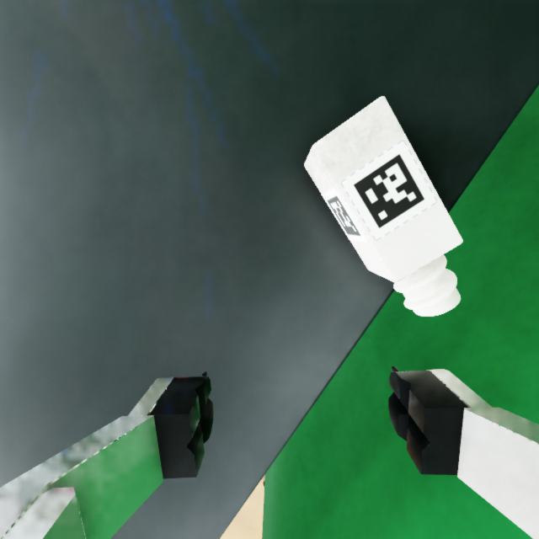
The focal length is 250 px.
Question: How far is the fingertip position from point column 210, row 397? A rough figure will do.
Answer: Right now, point column 210, row 397 is 9 cm from the gripper tips.

Question: What's the remaining forward stroke to point column 262, row 464? A rough figure will do.
Answer: Depth-wise, along the approach, point column 262, row 464 lies in front of the fingers by 6 cm.

Question: Which direction and how far sideways to align the fingertips with point column 140, row 7? A rough figure will do.
Answer: The sideways correction needed to align the end effector with point column 140, row 7 is 7 cm left.

Question: Should the hand be moved left or right to match up with point column 262, row 464?
Answer: To center on point column 262, row 464, the arm must translate left.

